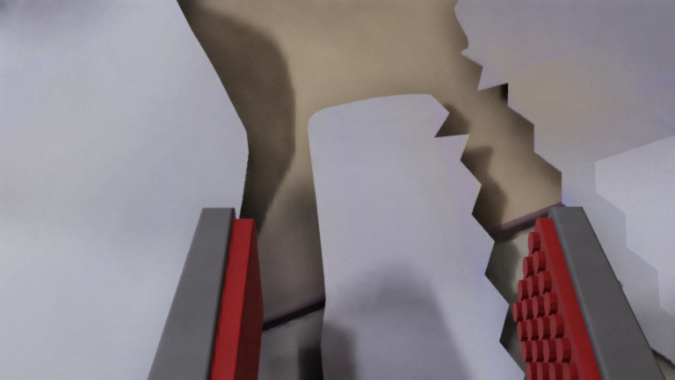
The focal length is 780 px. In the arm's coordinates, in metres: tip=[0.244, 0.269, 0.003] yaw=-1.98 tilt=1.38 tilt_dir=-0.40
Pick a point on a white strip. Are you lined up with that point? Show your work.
White strip: at (381, 289)
Going straight down, the gripper lands at: (386, 334)
Error right in the picture ~ 0.000 m
Error up in the picture ~ 0.009 m
Picture right, in the arm's axes = (cos(yaw), sin(yaw)) = (cos(-1.98), sin(-1.98)) = (-0.398, -0.917)
Picture up, in the arm's axes = (-sin(yaw), cos(yaw)) = (0.917, -0.398)
Move = error right * picture right + error up * picture up = 0.000 * (-0.398, -0.917) + 0.009 * (0.917, -0.398) = (0.008, -0.004) m
Target = tip + move = (0.244, 0.269) + (0.008, -0.004) = (0.252, 0.265) m
Distance to move = sqrt(0.008**2 + (-0.004)**2) = 0.009 m
Lined up (within 0.02 m)? 0.009 < 0.02, so yes
